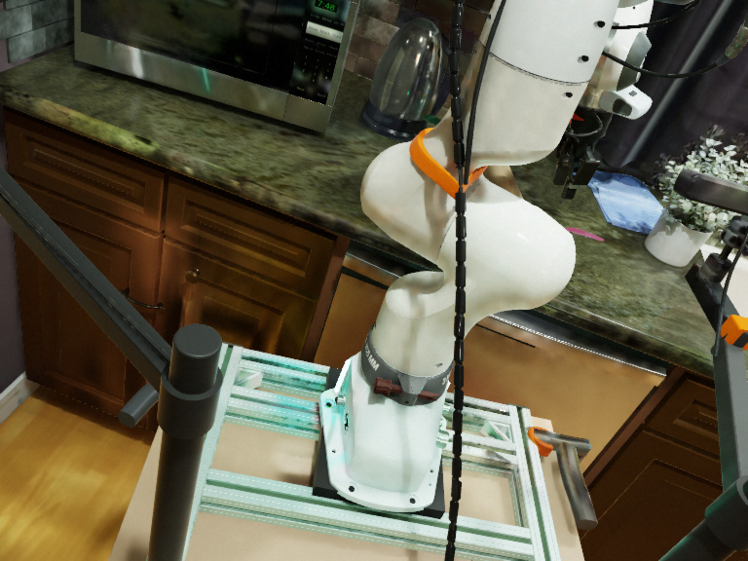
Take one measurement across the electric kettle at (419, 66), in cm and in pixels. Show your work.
Physical size ~ 21.9 cm
Opposite edges: (388, 128), (438, 29)
Size in pixels = sqrt((438 - 388)**2 + (128 - 29)**2) = 111 px
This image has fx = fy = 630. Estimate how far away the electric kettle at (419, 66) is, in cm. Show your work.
Depth = focal length * physical size / size in pixels = 630 * 21.9 / 111 = 124.3 cm
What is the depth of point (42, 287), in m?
1.388
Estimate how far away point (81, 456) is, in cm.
160.0
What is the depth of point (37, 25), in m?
1.190
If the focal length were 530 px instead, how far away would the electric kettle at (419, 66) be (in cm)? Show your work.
Depth = focal length * physical size / size in pixels = 530 * 21.9 / 111 = 104.6 cm
